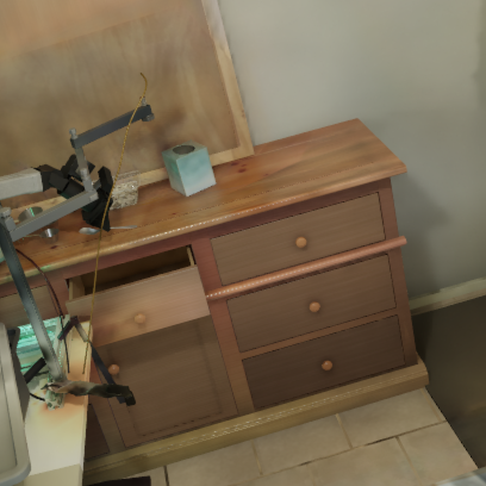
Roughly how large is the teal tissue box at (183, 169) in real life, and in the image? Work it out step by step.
Physical size ≈ 14.7 cm
Opposite edges: (168, 174), (210, 162)
Apparent size = √((210 - 168)² + (174 - 162)²) = 44 px
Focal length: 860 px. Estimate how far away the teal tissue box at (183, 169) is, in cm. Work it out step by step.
Distance from the camera = focal length × physical size / apparent size = 860 × 14.7 / 44 = 287.3 cm
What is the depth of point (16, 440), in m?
1.70
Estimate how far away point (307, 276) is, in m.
2.79
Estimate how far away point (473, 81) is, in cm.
308.8
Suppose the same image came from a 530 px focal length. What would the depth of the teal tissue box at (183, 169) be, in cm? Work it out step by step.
Distance from the camera = focal length × physical size / apparent size = 530 × 14.7 / 44 = 177.1 cm
